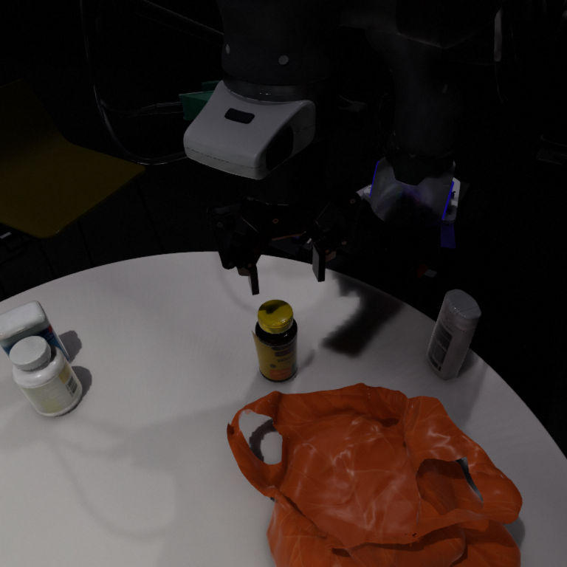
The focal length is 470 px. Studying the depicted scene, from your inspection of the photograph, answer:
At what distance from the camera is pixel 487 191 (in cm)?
101.2

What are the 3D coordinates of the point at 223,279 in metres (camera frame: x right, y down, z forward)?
(-0.093, -0.006, 0.724)

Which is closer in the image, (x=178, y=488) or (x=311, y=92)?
(x=311, y=92)

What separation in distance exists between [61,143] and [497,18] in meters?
1.55

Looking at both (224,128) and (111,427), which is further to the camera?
(111,427)

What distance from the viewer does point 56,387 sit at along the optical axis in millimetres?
531

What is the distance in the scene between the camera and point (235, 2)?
284 mm

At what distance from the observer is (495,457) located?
510 mm

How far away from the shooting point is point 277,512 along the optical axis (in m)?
0.44

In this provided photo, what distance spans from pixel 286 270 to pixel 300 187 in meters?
0.36

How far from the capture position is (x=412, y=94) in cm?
73.0

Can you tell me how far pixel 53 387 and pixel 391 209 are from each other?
0.63m

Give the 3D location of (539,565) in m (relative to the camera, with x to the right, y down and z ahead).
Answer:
(0.237, 0.262, 0.434)

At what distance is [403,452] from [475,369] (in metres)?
0.16

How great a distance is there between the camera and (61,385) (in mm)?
536

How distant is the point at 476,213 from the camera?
95.6cm

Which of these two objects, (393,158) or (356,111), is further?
(356,111)

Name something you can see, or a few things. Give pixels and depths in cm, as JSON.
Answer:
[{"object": "white bottle", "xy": [46, 382], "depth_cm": 51.7}, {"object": "yellow lidded bottle", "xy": [283, 346], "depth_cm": 53.4}, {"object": "yellow furniture", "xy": [29, 146], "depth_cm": 155.2}, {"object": "orange plastic bag", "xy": [323, 505], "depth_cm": 47.8}]
